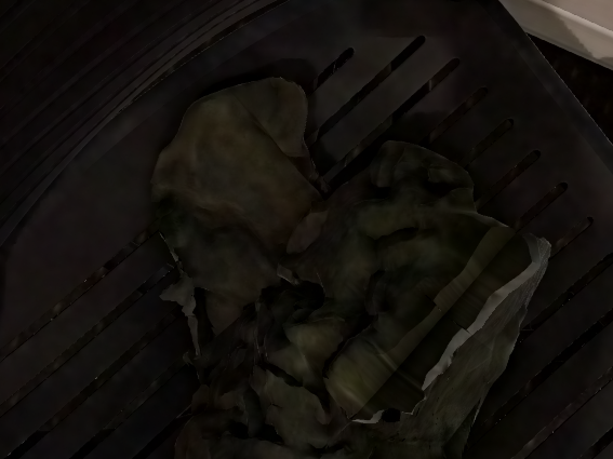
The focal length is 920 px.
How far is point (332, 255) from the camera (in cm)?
49.4
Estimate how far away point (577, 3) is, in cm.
81.2
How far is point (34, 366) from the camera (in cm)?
55.1
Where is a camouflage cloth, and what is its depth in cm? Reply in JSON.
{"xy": [324, 378], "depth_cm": 45.3}
